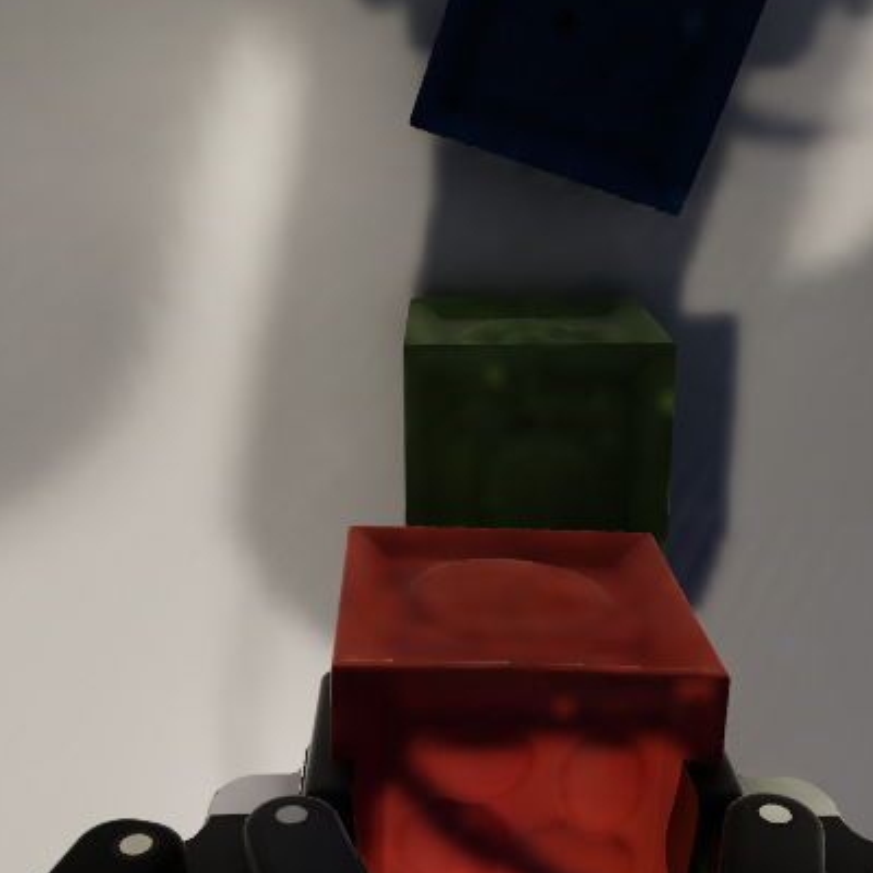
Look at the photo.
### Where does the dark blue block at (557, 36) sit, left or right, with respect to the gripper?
Right.

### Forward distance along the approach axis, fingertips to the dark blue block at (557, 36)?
5.5 cm.

